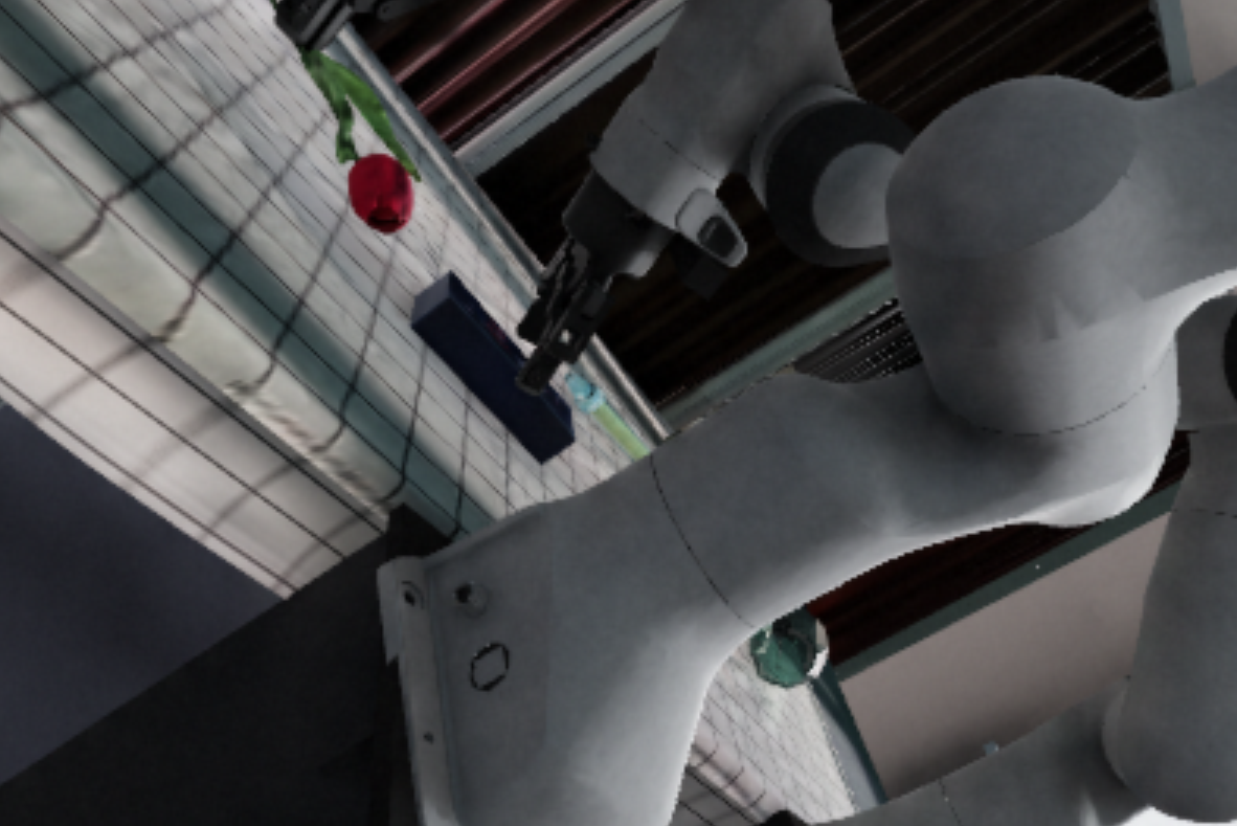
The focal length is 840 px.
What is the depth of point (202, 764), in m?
0.446
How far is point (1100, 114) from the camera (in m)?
0.304
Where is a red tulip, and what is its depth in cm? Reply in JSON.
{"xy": [378, 193], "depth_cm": 43.9}
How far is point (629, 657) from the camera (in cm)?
38.6
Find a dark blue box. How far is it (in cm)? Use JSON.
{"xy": [450, 334], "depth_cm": 63.9}
